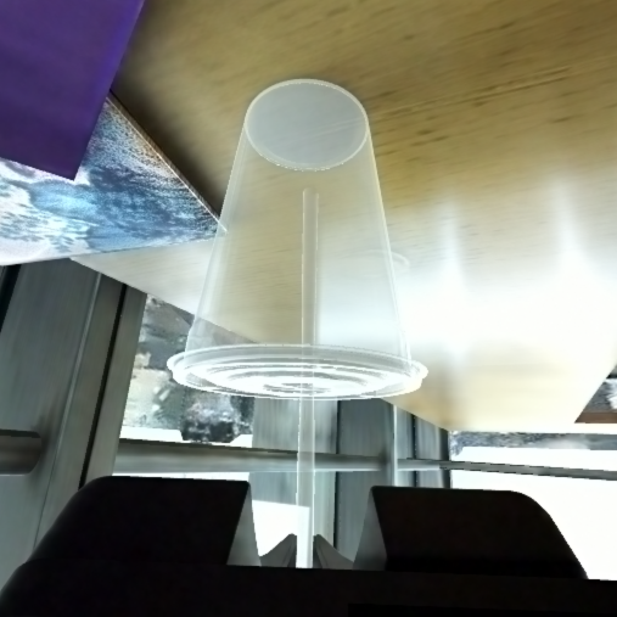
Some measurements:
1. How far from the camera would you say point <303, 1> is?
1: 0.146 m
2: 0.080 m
1
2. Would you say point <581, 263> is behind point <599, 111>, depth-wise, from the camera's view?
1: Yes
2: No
1
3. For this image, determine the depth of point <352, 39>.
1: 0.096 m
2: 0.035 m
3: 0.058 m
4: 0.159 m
4
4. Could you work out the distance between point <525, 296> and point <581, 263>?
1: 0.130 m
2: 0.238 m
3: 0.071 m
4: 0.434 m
3
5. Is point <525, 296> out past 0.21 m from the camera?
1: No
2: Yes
2
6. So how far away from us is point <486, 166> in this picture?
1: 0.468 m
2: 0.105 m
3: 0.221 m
3
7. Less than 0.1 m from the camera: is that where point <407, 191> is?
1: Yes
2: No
2
